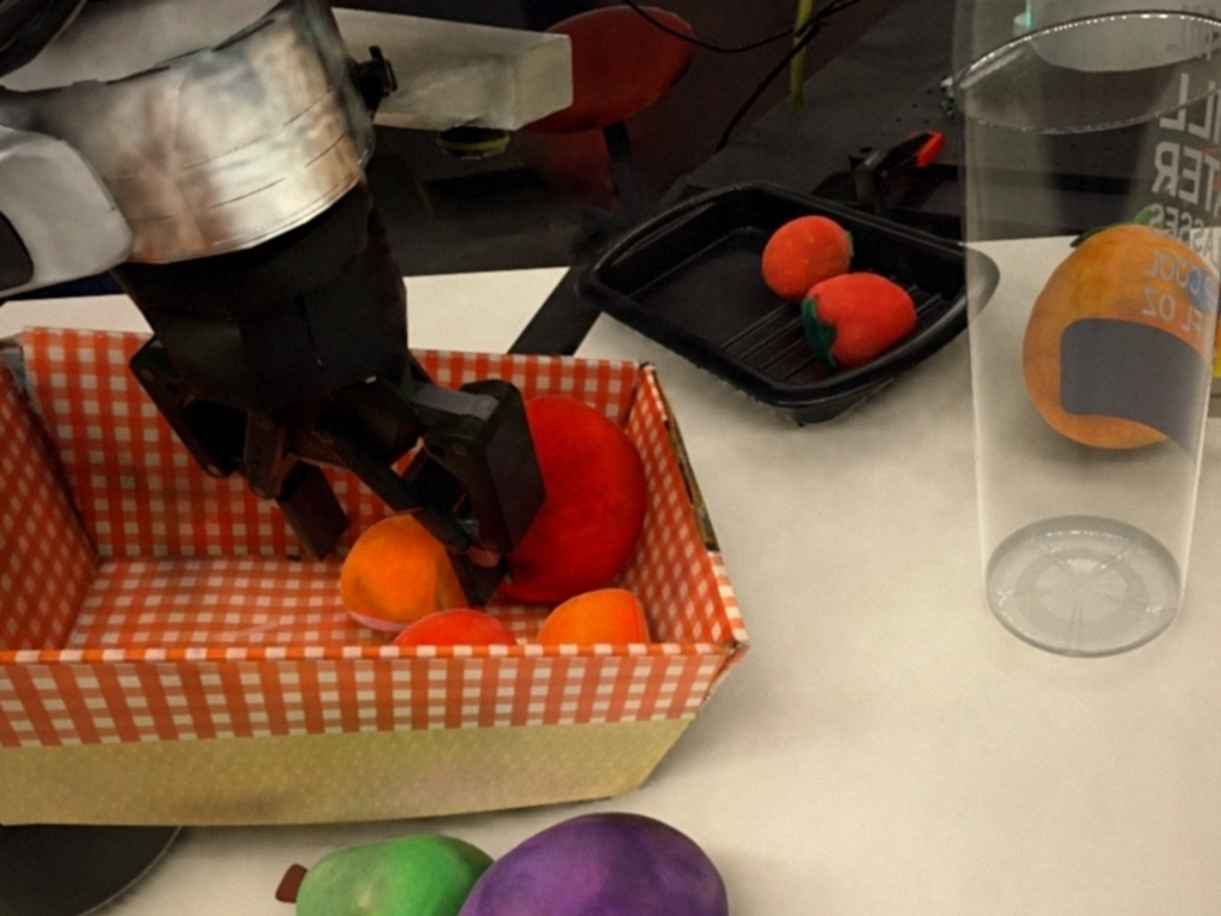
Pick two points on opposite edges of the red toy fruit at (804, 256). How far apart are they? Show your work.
Real size ≈ 5.2 cm
Endpoints: (766, 280), (845, 231)
Size in pixels = √((845 - 766)² + (280 - 231)²) = 93 px
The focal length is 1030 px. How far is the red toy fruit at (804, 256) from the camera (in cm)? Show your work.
Distance = focal length · real size / size in pixels = 1030 · 5.2 / 93 = 57.6 cm
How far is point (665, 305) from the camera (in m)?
0.650
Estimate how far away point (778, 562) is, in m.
0.464
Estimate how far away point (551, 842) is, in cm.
30.2
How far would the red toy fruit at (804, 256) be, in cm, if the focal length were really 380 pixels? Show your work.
Distance = focal length · real size / size in pixels = 380 · 5.2 / 93 = 21.2 cm
